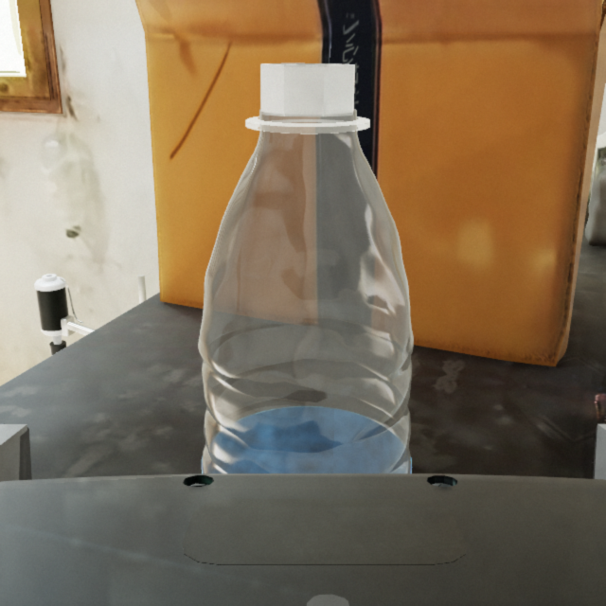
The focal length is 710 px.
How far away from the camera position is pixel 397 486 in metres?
0.07

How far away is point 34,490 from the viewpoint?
0.07m

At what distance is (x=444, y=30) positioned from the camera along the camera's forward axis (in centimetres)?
47.5

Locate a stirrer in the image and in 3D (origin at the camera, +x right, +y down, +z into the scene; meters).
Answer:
[49,304], at (-0.453, 0.003, 1.273)

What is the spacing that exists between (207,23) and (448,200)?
0.23 meters

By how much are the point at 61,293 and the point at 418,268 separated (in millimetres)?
906

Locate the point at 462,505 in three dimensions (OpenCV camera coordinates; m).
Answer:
(0.015, 0.018, 0.065)

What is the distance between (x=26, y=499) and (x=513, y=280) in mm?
480

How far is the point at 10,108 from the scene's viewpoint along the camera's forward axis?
53.07 inches

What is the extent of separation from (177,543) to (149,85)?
1.907 feet

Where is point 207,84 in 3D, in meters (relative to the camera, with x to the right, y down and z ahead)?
(-0.076, -0.174, 0.566)

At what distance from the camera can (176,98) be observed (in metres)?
0.58

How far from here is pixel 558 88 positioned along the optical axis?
45.7 centimetres

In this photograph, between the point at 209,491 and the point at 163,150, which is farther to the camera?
the point at 163,150

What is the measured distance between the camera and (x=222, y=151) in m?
0.58

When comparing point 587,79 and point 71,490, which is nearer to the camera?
point 71,490

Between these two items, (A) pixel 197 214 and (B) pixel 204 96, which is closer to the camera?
(B) pixel 204 96

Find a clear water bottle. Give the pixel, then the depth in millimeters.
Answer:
(278, 364), 175 millimeters

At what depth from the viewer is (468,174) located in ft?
1.64
